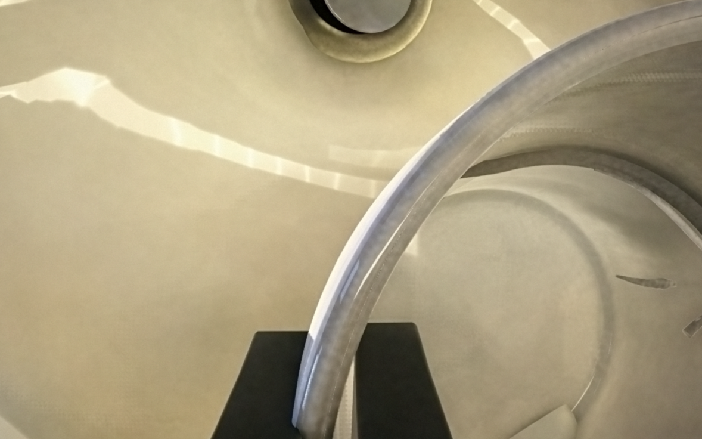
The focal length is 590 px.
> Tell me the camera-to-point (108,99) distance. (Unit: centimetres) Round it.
22 cm.
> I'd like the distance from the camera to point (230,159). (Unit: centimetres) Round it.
23 cm.
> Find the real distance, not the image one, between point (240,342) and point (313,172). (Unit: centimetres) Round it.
7 cm.
